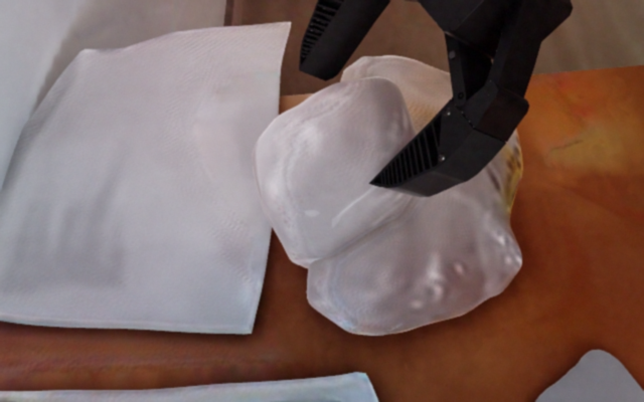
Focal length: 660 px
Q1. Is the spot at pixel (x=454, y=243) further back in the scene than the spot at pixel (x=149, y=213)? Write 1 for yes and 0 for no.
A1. 0

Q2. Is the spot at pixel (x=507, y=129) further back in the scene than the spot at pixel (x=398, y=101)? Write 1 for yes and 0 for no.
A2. 0

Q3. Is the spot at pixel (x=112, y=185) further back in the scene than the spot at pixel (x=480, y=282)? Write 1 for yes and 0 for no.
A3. 1

